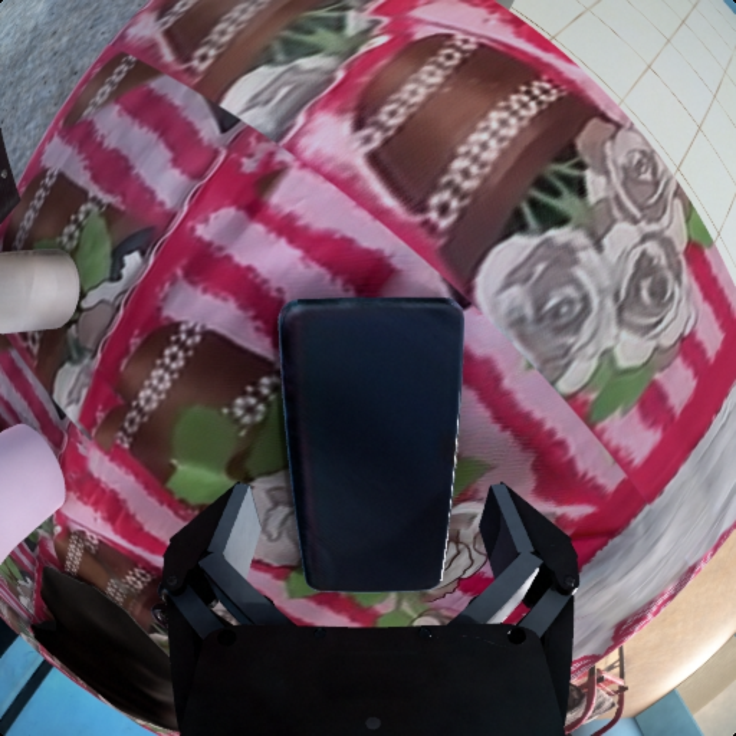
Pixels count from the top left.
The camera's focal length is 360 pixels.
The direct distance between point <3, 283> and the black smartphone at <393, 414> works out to 7.4 in.
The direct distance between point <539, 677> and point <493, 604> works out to 1.3 in.
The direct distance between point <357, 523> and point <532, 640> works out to 4.5 in.
